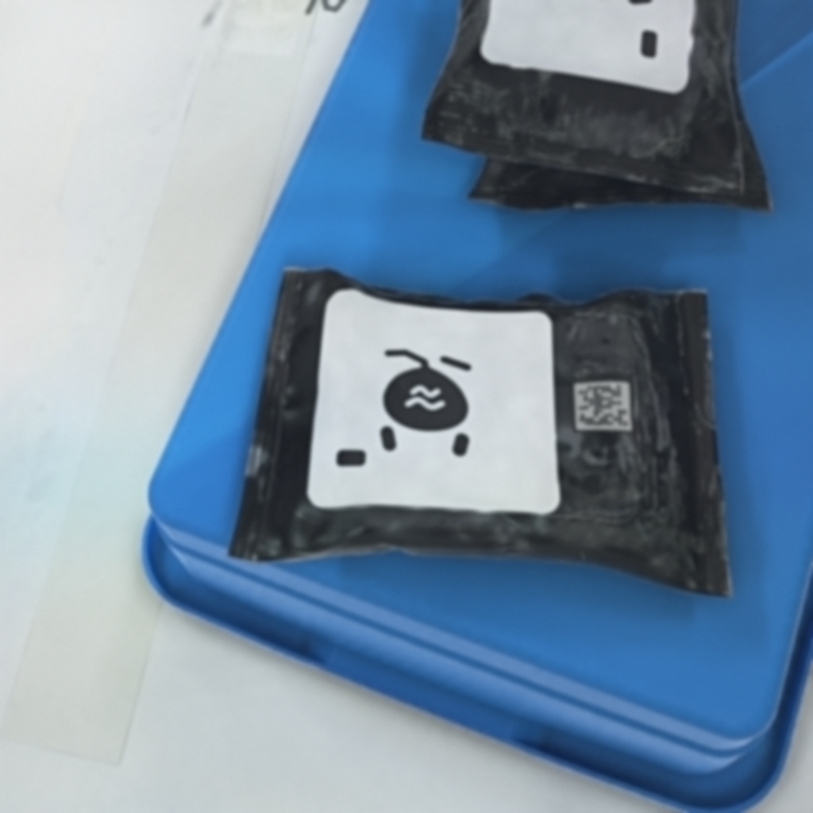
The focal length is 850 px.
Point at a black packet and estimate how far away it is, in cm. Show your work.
Position in the image: (589, 397)
Edge pixels: (257, 409), (717, 443)
Apparent size = √((717 - 257)² + (443 - 409)²) = 461 px
Actual size ≈ 12.6 cm
Depth = focal length × actual size / apparent size = 850 × 12.6 / 461 = 23.2 cm
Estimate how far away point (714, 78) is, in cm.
22.6
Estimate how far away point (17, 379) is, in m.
0.36
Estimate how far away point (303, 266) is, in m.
0.28
